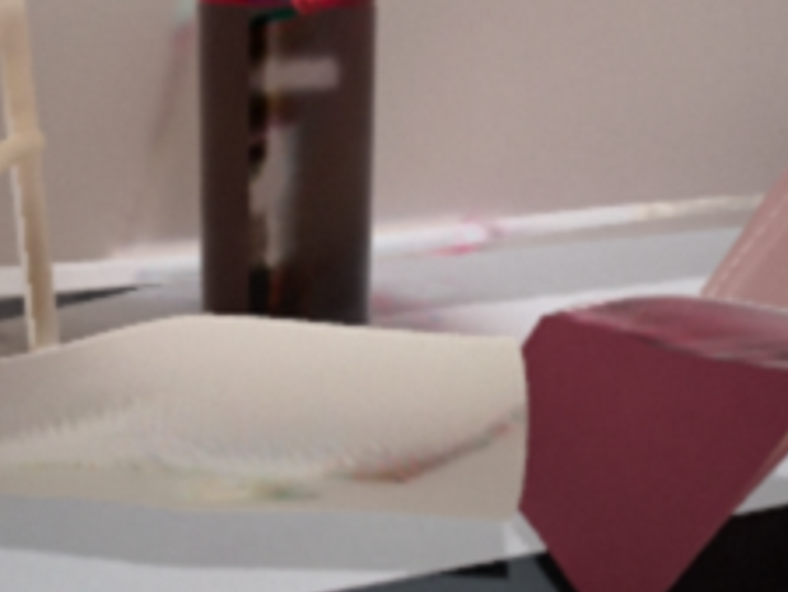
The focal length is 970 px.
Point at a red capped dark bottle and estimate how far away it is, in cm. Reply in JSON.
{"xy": [313, 232], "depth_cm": 34.1}
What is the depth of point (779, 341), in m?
0.225
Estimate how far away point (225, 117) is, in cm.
33.7
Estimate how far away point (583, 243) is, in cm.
53.6
